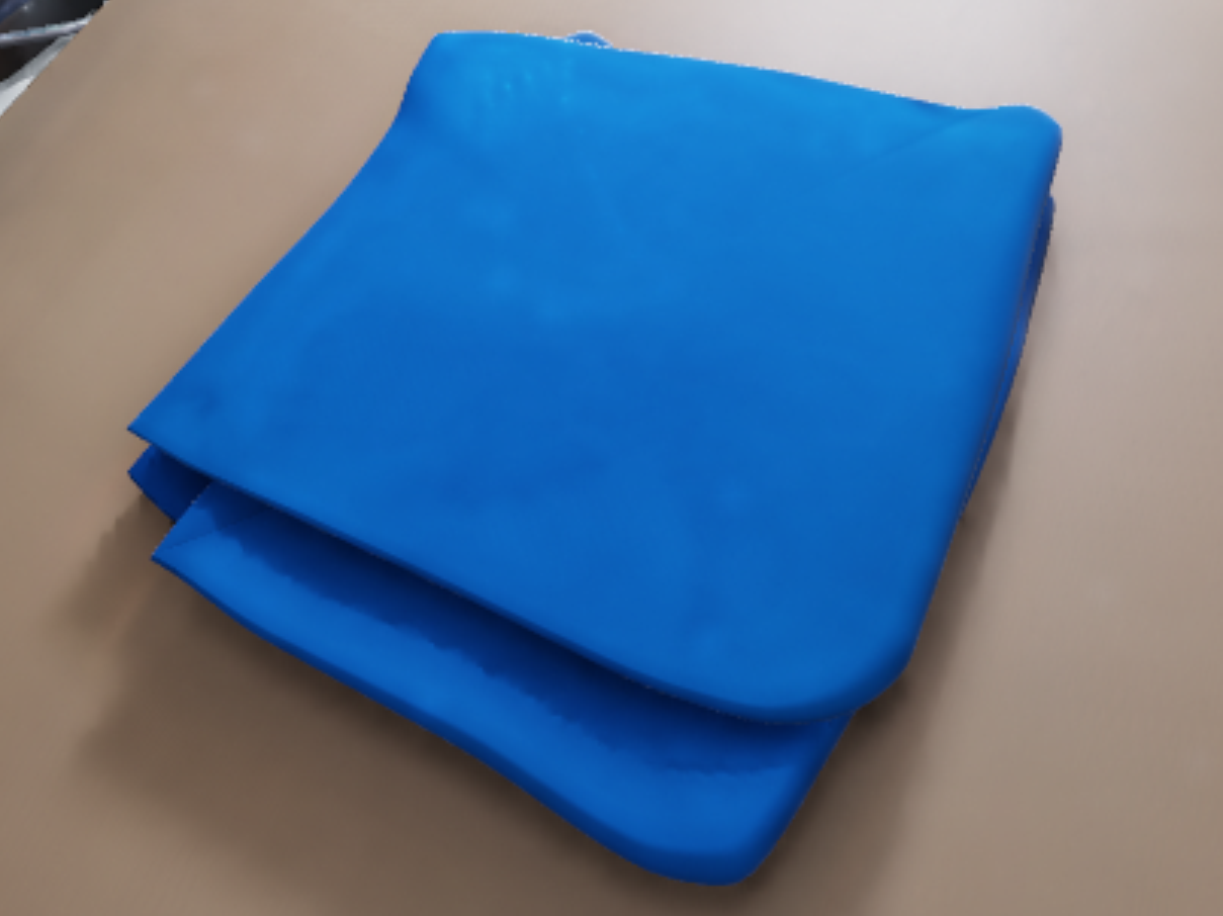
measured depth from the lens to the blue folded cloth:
24 centimeters.
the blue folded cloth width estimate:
18 centimeters.
